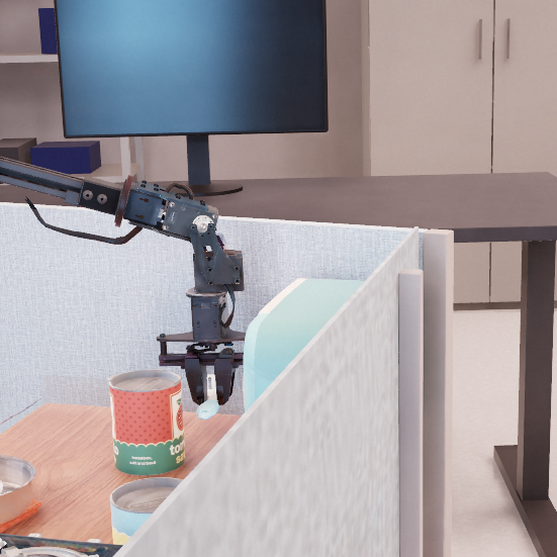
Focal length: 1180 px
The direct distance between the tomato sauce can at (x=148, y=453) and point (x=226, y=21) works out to 1.73 m.
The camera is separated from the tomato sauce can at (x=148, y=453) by 1.06 m.
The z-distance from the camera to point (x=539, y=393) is 2.61 m.
